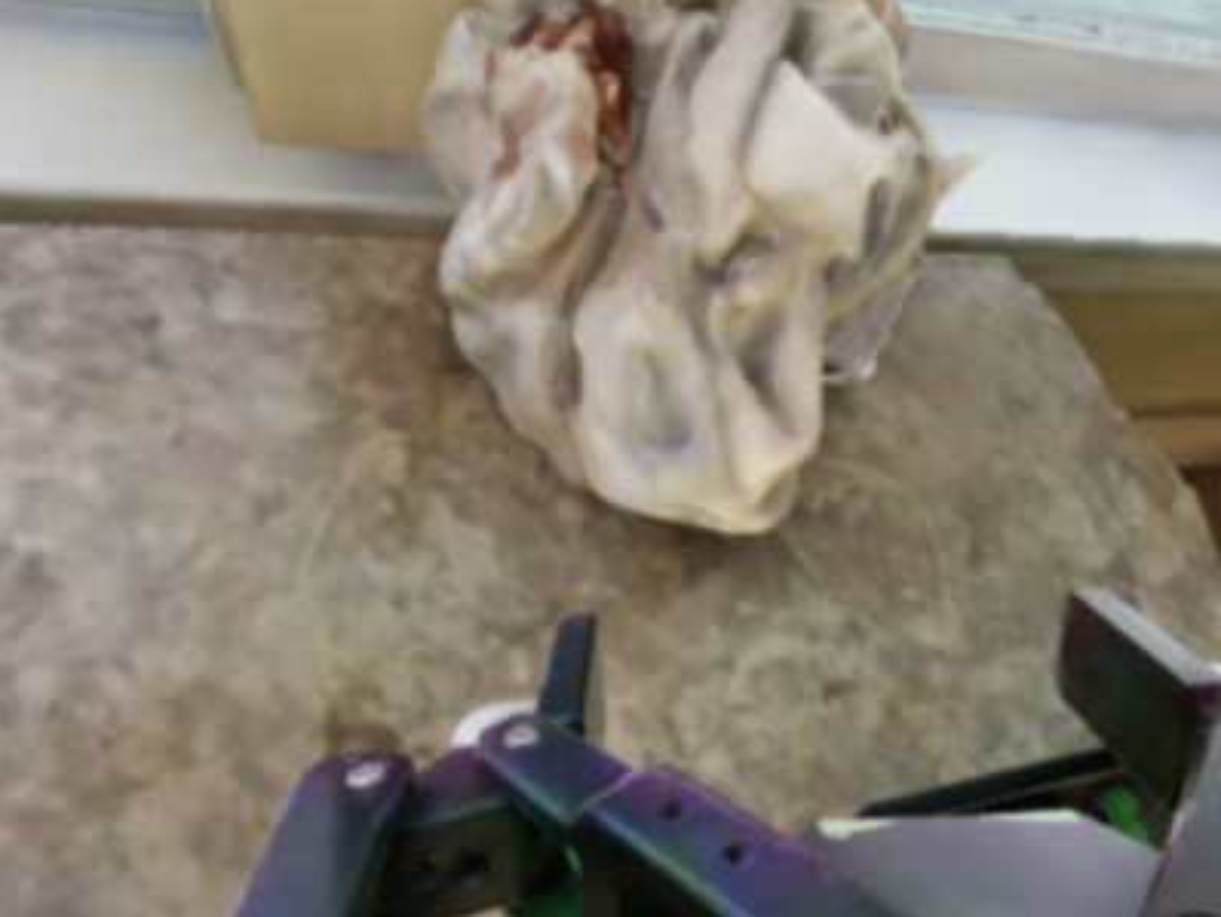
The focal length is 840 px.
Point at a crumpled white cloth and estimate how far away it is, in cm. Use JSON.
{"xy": [697, 243], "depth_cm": 23.5}
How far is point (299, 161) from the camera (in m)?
0.349
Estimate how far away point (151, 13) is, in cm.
35.1
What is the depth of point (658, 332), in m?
0.229
